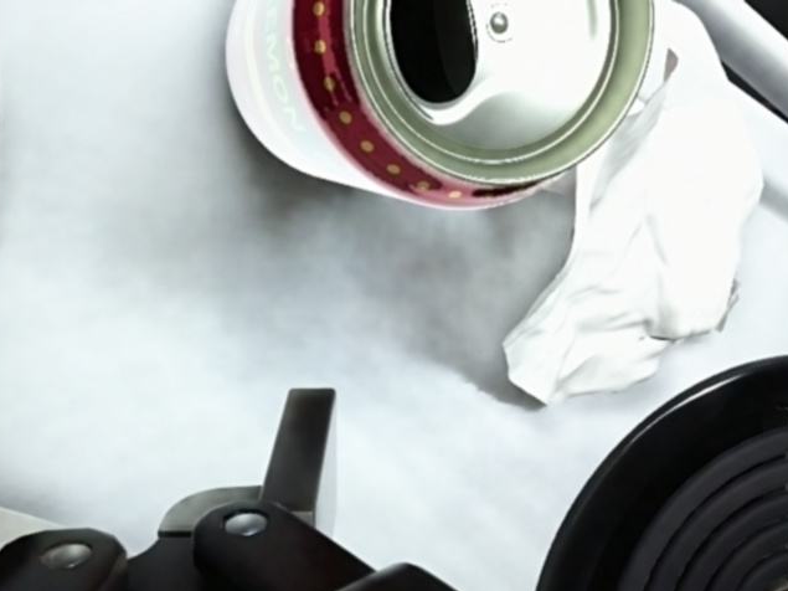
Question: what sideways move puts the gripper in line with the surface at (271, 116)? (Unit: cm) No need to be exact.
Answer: Just about 6 centimetres to the left.

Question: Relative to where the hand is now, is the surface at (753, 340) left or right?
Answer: My answer: right.

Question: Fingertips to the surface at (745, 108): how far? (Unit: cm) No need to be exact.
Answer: approx 18 centimetres

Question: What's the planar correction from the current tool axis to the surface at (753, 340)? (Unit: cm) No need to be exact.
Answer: You'd move 8 centimetres to the right and 5 centimetres down.

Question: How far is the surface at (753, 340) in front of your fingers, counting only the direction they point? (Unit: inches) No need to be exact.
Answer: 6 inches or so.

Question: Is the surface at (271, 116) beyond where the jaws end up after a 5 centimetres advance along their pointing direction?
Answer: Yes.

